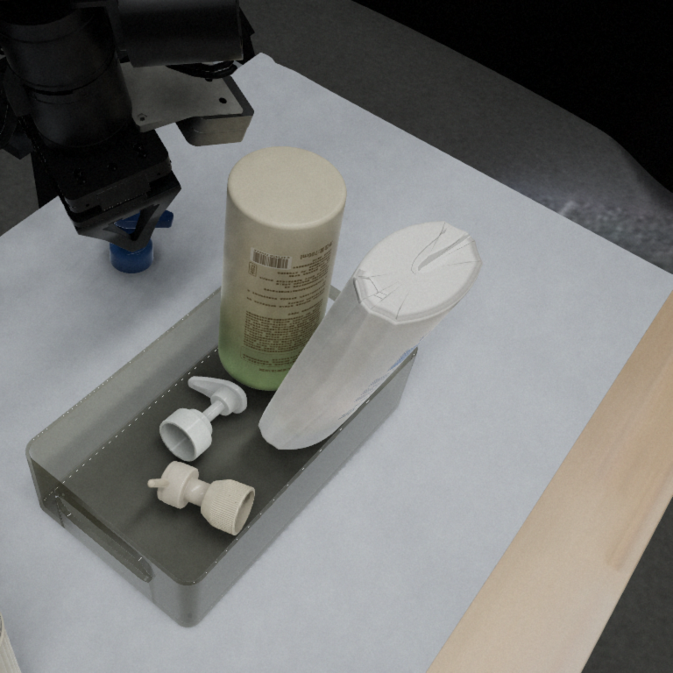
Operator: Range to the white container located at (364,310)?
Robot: About 549 millimeters
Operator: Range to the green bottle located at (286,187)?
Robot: About 627 millimeters
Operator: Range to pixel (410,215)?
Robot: About 924 millimeters
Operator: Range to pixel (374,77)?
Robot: About 2030 millimeters
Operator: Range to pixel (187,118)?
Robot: About 595 millimeters
